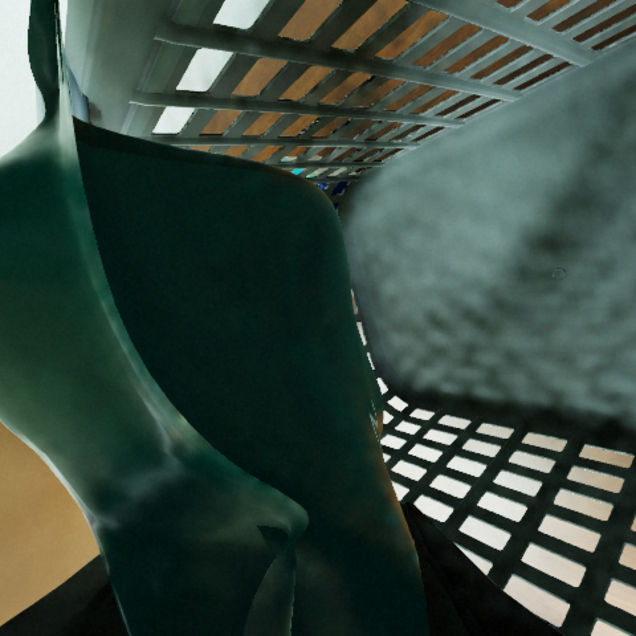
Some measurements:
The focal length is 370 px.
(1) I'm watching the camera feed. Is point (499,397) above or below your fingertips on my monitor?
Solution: Above.
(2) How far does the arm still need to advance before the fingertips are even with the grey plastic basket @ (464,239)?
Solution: Approximately 22.8 centimetres.
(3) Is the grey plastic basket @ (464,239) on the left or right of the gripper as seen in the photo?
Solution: Right.
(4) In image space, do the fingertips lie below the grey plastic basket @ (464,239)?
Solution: Yes.
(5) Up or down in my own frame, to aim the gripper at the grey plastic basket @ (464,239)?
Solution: Up.
